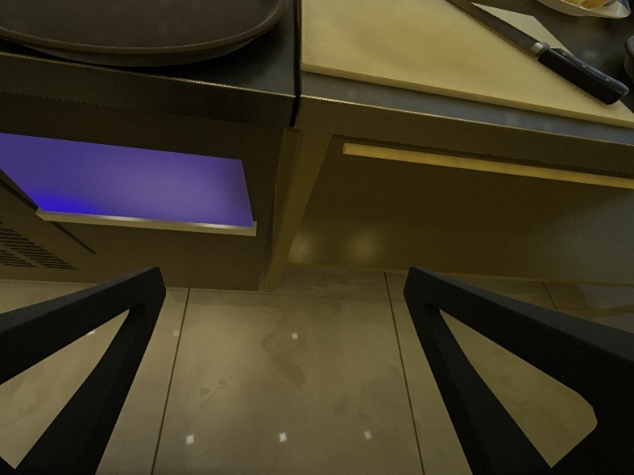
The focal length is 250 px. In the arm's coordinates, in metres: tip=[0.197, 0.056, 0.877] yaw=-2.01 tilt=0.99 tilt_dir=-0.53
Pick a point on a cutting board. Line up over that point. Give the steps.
Cutting board: at (389, 28)
Going straight down, the gripper lands at: (250, 359)
Error right in the picture ≈ 0.146 m
Error up in the picture ≈ 0.374 m
Picture right, in the arm's axes = (cos(yaw), sin(yaw)) = (cos(-2.01), sin(-2.01)) = (-0.425, -0.905)
Picture up, in the arm's axes = (-sin(yaw), cos(yaw)) = (0.905, -0.425)
Move = error right * picture right + error up * picture up = 0.146 * (-0.425, -0.905) + 0.374 * (0.905, -0.425) = (0.276, -0.291) m
New position = tip + move = (0.197, 0.056) + (0.276, -0.291) = (0.473, -0.235) m
Length of the move = sqrt(0.276^2 + (-0.291)^2) = 0.401 m
Lined up before the move (within 0.02 m)? 0.401 >= 0.02, so no
